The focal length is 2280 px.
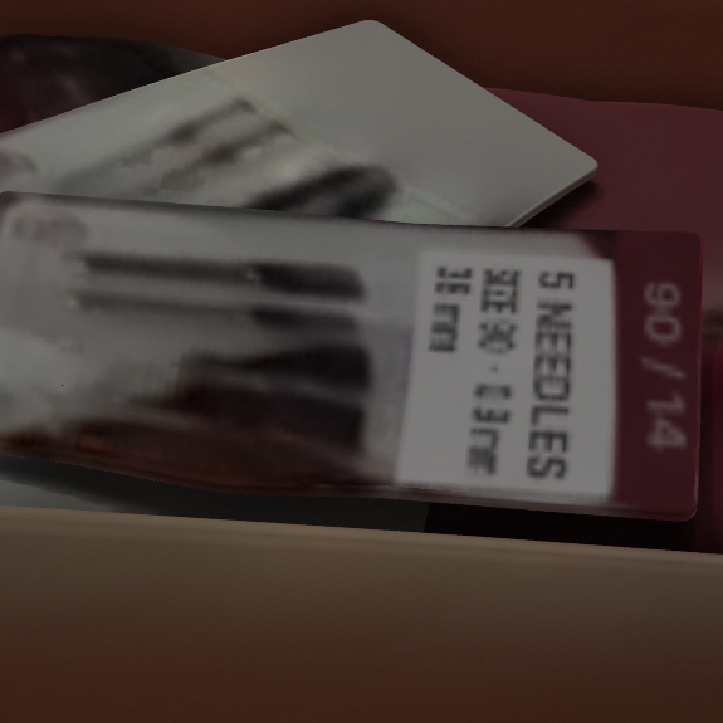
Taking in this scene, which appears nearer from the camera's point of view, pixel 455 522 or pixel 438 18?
pixel 455 522

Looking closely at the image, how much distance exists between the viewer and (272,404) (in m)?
0.287

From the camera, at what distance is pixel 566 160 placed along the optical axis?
345mm

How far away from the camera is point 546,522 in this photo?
28.3 centimetres

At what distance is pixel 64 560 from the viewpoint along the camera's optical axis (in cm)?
25.8

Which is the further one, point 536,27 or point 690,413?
point 536,27

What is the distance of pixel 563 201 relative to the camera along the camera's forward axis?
1.134ft

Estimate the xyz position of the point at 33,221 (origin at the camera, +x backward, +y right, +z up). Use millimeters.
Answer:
(-314, -45, 19)

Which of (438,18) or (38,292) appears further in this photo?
(438,18)

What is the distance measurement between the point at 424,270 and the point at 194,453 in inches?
1.80

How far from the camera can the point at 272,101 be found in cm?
34.7

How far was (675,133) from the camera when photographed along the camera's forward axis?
36.2 centimetres

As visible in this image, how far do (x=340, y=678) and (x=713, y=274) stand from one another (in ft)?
0.316

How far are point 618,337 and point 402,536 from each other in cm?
5.1

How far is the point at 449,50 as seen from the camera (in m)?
0.381

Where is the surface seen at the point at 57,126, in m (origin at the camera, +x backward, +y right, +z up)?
(-0.336, -0.045, 0.035)

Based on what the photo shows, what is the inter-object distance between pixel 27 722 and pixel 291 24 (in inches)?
5.93
